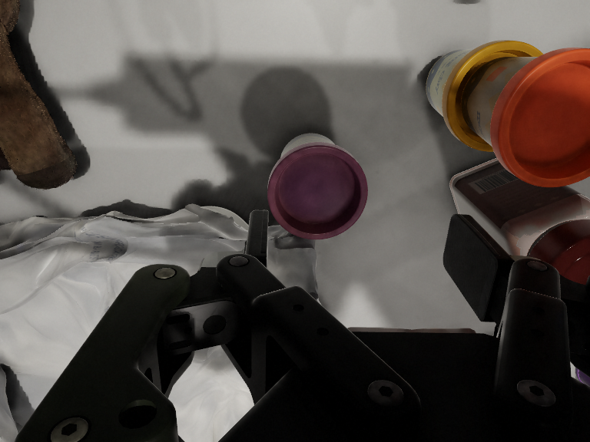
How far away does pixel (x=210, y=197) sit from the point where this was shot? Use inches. about 11.2 in
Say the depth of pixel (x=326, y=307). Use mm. about 322 mm
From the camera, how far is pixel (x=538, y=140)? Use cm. about 17.5 cm
